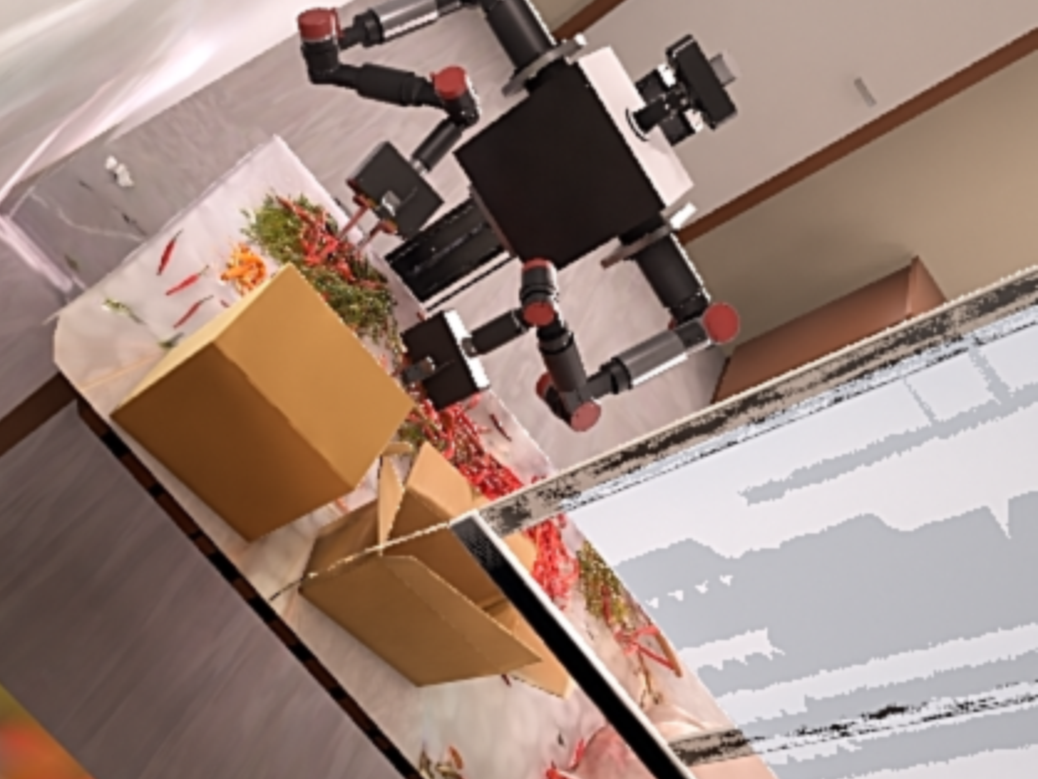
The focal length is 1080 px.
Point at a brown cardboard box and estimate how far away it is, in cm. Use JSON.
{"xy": [326, 408], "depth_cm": 135.5}
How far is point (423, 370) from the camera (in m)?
1.702
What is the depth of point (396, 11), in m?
1.892
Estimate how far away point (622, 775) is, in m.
1.762
